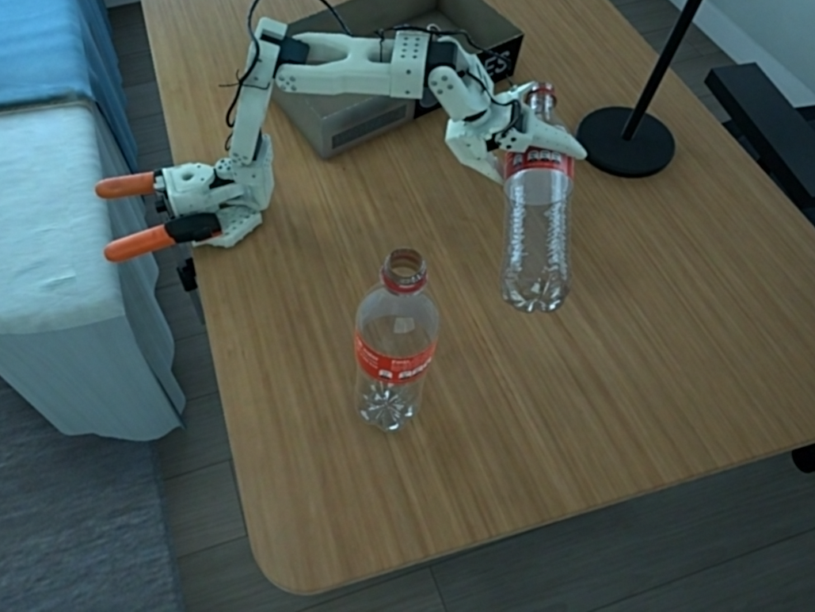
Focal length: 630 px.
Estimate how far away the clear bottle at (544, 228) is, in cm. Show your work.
True span ≈ 5.9 cm
Edges: (503, 228), (570, 229)
Span in pixels = sqrt((570 - 503)^2 + (229 - 228)^2) = 67 px
Depth = focal length * true span / span in pixels = 630 * 5.9 / 67 = 55.5 cm
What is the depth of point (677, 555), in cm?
122.2
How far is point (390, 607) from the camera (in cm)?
119.2
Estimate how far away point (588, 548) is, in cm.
123.4
